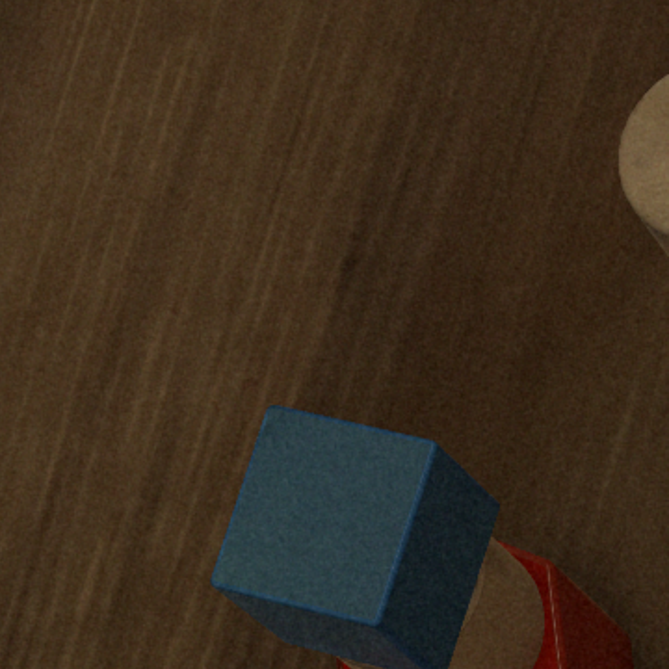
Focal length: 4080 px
Determine whether the blue cube @ (376, 539) is narrower than 8 cm.
Yes

What is the depth value of the short wooden cylinder @ (493, 666)? (in cm)
61.7 cm

